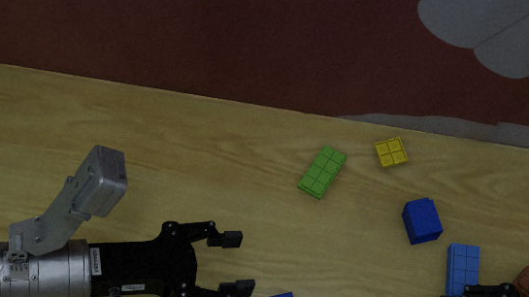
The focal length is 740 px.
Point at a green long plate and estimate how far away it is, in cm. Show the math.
Location: (330, 168)
Endpoints: (307, 193), (335, 150)
Apparent size = √((335 - 307)² + (193 - 150)²) = 51 px
True size ≈ 6.3 cm
Depth = focal length × true size / apparent size = 740 × 6.3 / 51 = 91.4 cm
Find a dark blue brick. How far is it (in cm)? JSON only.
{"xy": [429, 221], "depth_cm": 82.2}
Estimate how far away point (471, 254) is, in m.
0.818
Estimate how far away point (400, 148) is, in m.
0.881
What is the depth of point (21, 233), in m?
0.607
